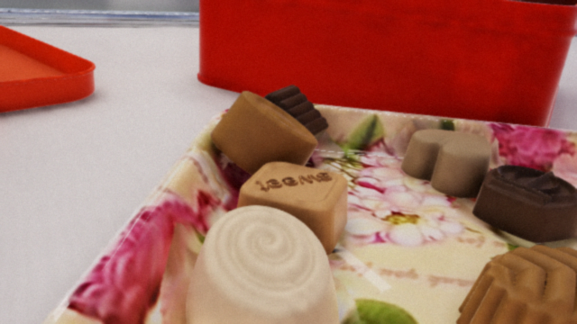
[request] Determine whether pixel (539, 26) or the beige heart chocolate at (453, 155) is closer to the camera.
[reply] The beige heart chocolate at (453, 155).
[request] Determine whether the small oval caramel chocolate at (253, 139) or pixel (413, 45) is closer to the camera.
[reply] The small oval caramel chocolate at (253, 139).
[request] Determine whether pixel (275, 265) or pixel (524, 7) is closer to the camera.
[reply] Pixel (275, 265).
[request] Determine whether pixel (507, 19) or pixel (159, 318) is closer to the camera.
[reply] Pixel (159, 318).
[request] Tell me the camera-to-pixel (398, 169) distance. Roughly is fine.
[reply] 17 cm.
